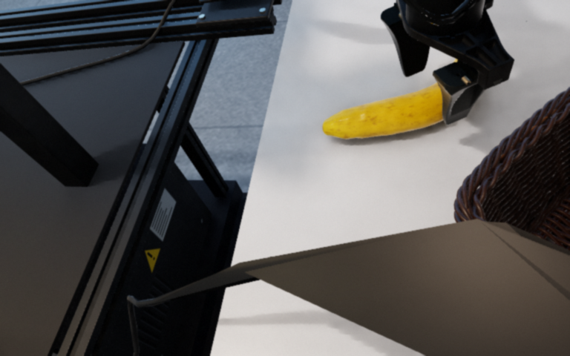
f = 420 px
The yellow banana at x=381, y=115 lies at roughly 41.0 cm from the camera.
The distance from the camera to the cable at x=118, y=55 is 66.6 cm.
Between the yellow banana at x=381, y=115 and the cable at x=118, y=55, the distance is 45.8 cm.
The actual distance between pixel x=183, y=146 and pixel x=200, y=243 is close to 23.6 cm.
